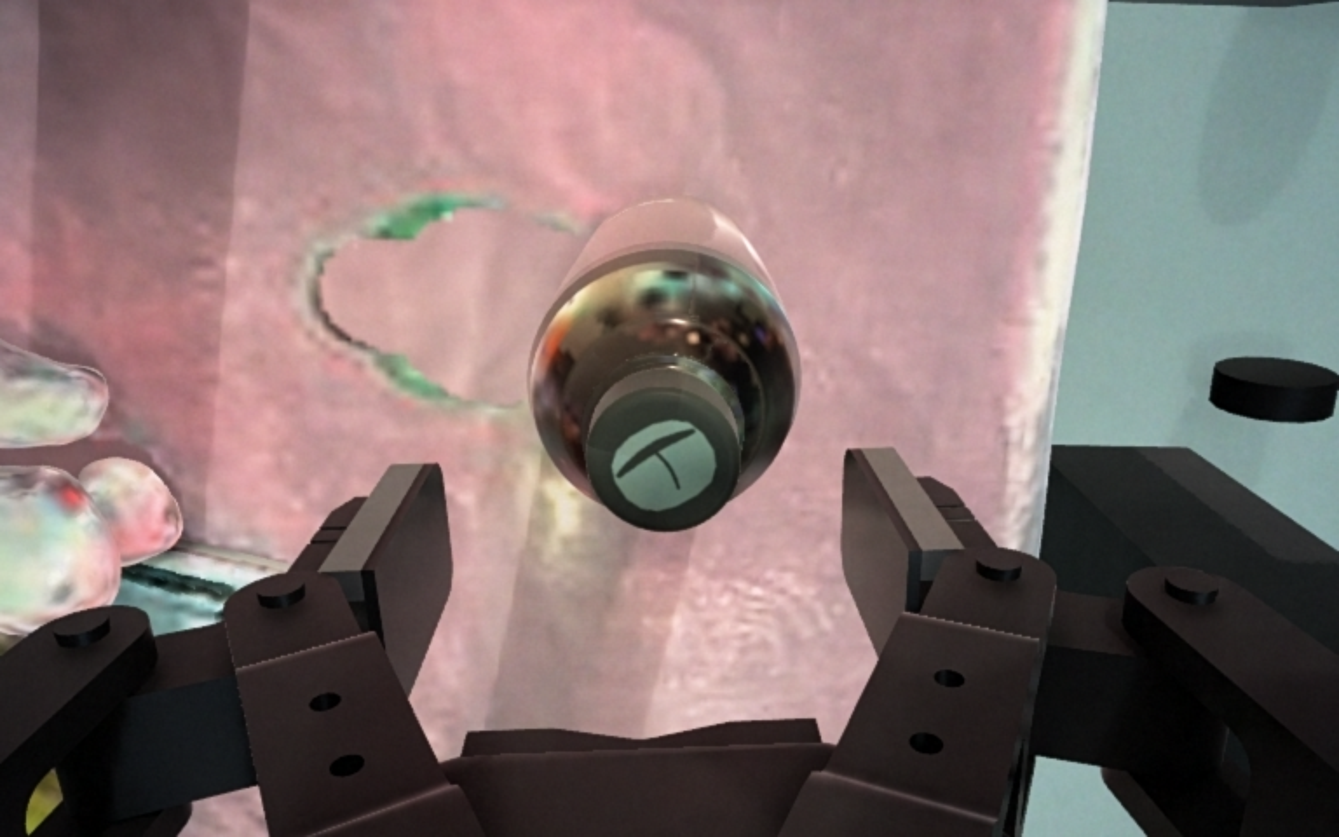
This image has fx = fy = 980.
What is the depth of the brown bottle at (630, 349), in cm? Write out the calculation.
Actual span ≈ 5.8 cm
Edge pixels: (530, 352), (796, 345)
Span in pixels = sqrt((796 - 530)^2 + (352 - 345)^2) = 266 px
Depth = focal length * actual span / span in pixels = 980 * 5.8 / 266 = 21.4 cm
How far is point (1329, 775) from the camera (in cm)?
7.7
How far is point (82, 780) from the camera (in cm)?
10.0
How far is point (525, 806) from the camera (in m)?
0.076
